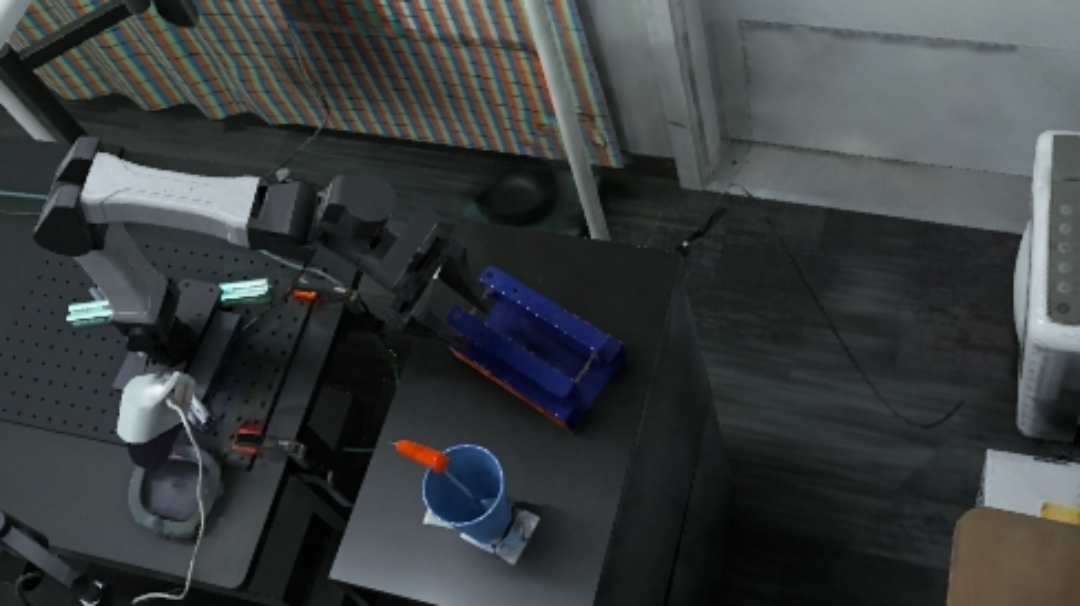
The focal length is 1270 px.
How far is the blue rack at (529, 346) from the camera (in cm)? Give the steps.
Actual size ≈ 12.0 cm
Edges: (503, 386), (557, 305)
Apparent size = √((557 − 503)² + (386 − 305)²) = 97 px
Depth = focal length × actual size / apparent size = 1270 × 12.0 / 97 = 157.1 cm
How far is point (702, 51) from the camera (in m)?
2.585
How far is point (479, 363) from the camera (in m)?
1.576
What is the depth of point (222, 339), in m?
1.756
